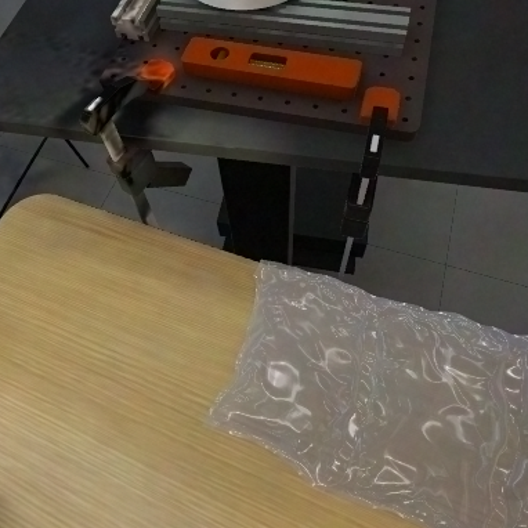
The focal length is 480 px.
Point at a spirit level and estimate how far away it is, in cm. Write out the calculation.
Position in the image: (212, 51)
Opposite edges: (182, 55), (359, 81)
Apparent size = sqrt((359 - 182)^2 + (81 - 55)^2) = 179 px
Physical size: about 16.5 cm
Depth = focal length * physical size / apparent size = 480 * 16.5 / 179 = 44.2 cm
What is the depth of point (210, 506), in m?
0.394
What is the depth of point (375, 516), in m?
0.378
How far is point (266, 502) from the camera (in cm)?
39.1
